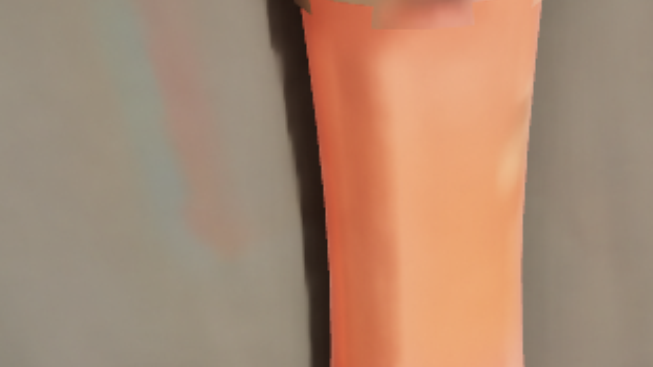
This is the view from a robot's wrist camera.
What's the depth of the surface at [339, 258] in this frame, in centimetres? 13
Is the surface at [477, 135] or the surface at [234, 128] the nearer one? surface at [477, 135]
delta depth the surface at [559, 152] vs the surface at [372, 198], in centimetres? 2
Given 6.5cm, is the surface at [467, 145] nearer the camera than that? No.
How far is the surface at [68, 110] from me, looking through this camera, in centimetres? 14
